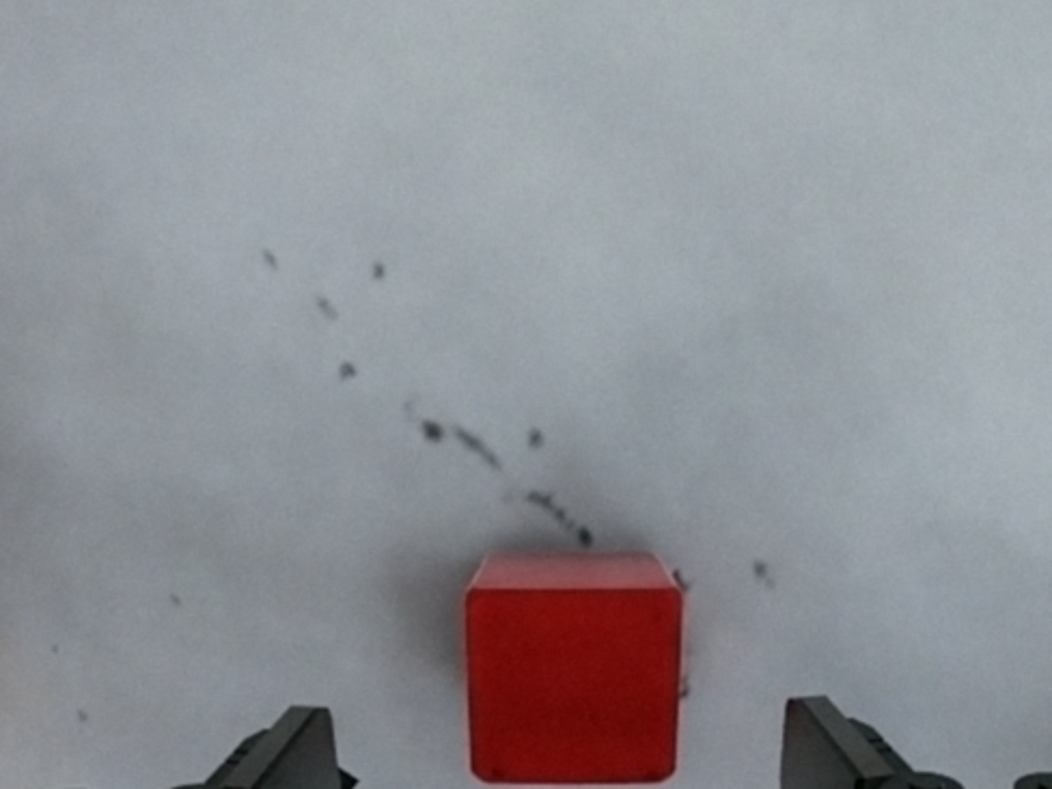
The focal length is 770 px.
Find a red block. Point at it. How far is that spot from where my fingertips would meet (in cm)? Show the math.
Where the fingertips would meet: pixel (558, 741), depth ~ 14.4 cm
Red block: pixel (568, 624), depth ~ 16.5 cm
Forward = object depth - fingertip depth = 16.5 - 14.4 = 2.1 cm
Right of the fingertips ~ 0.2 cm
Down from the fingertips ~ -2.0 cm
Distance = sqrt(forward**2 + right**2 + down**2) = sqrt(2.1**2 + 0.2**2 + (-2.0)**2) = 2.9 cm
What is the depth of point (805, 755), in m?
0.12
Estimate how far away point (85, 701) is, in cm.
22.2
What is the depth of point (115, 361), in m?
0.21
